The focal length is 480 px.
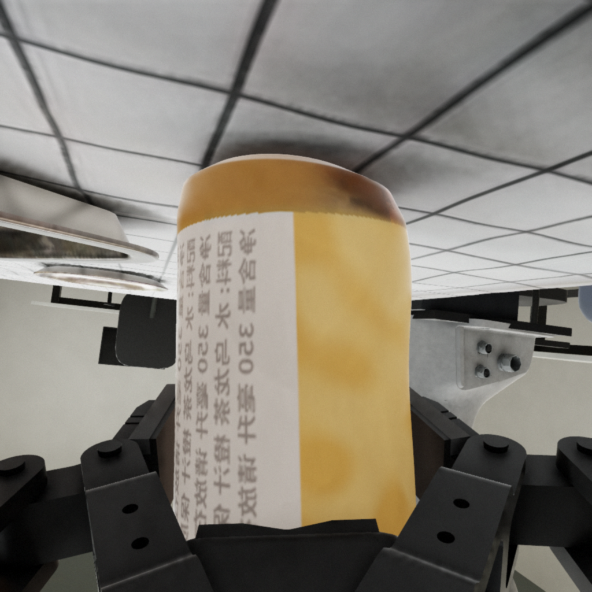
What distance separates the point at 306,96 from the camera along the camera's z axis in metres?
0.091

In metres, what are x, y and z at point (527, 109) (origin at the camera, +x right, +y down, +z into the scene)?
(0.042, -0.034, 0.088)

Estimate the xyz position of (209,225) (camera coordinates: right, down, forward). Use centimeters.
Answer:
(-2.0, -1.6, 11.1)

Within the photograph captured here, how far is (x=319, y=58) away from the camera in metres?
0.079

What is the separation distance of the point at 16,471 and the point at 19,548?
1.5cm

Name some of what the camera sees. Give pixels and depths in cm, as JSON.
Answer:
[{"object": "silver plate", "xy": [108, 280], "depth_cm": 58.9}, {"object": "silver rectangular tray", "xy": [52, 217], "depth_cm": 17.6}]

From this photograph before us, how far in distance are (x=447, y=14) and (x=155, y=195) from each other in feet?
0.412

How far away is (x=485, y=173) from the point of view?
12.1 centimetres

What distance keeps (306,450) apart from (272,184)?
2.26 inches

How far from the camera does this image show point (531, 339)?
64.6 cm

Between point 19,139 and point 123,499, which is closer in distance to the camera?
point 123,499

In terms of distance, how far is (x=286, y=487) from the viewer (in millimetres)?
97

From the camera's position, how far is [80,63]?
88mm

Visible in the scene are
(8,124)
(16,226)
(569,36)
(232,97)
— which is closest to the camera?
(569,36)

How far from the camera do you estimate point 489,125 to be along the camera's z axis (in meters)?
0.096

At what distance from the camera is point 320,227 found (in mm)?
107

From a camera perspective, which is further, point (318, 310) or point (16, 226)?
point (16, 226)

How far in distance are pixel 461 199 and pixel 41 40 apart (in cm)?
11.3
